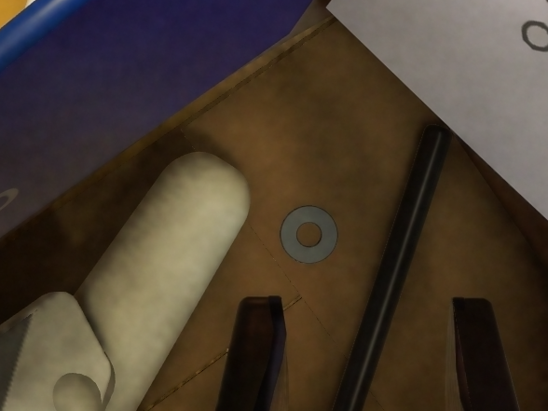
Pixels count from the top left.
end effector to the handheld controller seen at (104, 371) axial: 8.5 cm
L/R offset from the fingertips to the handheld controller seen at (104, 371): 7.4 cm to the left
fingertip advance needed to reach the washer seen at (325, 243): 14.1 cm
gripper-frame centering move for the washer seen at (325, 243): 1.2 cm to the left, then 6.8 cm down
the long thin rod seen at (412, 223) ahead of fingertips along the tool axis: 14.0 cm
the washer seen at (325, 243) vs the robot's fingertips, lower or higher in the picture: higher
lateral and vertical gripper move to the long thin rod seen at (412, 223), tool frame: 1.7 cm to the right, then 5.9 cm down
